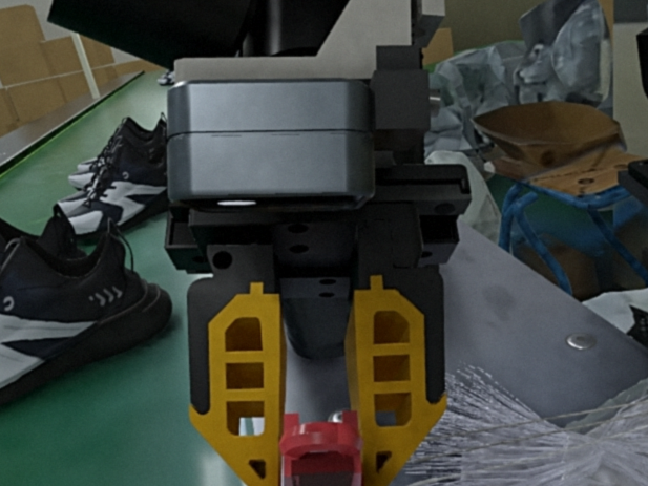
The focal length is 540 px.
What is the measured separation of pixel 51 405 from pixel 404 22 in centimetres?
42.6

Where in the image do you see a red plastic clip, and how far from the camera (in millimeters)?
[306, 485], 132 millimeters

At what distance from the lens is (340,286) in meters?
0.21

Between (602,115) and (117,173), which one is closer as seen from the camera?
(117,173)

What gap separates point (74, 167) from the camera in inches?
53.62

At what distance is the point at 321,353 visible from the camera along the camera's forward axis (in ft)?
1.21

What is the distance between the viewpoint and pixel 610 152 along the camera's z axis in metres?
1.29

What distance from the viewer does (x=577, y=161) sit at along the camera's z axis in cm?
129.7

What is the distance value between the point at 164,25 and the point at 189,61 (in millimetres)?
85

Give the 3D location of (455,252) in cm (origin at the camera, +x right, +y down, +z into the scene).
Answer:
(11.6, 0.8, 47.7)

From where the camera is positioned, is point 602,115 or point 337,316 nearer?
point 337,316

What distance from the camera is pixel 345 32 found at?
115mm

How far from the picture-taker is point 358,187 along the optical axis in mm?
105

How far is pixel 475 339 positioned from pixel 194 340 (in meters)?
0.24

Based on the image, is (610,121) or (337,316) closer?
(337,316)

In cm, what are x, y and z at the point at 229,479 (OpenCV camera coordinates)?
(-5.5, 13.8, 32.5)

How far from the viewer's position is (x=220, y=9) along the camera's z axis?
18.8cm

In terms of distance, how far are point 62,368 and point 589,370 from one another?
40.0cm

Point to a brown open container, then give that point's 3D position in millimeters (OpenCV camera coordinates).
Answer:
(573, 136), at (645, -274, 1385)
